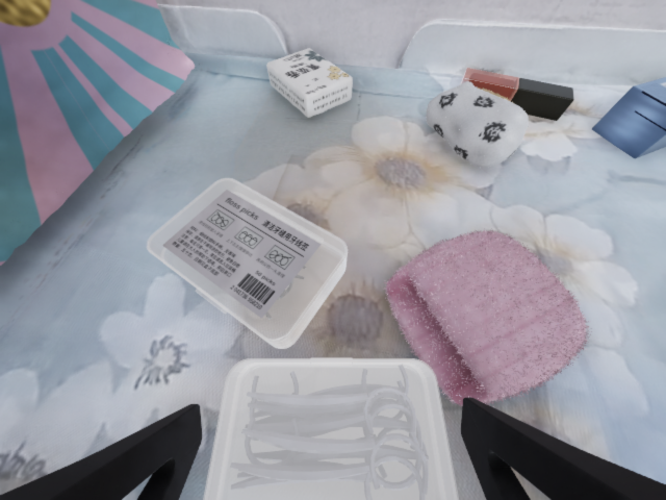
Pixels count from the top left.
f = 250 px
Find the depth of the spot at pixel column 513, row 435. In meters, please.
0.062m or so.

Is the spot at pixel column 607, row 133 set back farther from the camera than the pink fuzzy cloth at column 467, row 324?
yes

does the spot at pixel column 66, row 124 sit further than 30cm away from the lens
no

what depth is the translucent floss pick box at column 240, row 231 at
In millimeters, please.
Its depth is about 128mm.

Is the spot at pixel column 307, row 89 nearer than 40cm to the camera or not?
yes

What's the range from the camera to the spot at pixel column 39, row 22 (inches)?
About 5.1in from the camera.

